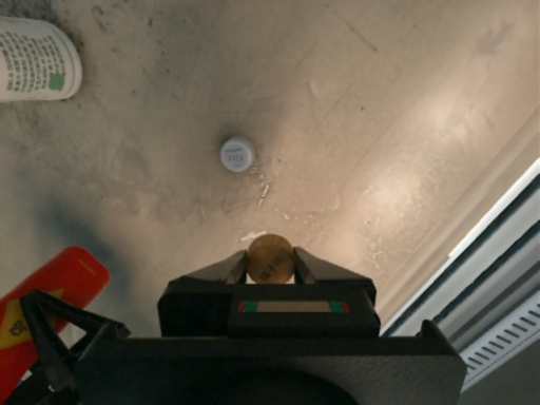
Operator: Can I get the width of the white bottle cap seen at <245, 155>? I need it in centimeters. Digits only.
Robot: 3.2
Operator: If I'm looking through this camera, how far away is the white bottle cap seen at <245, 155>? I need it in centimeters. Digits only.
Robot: 25.7
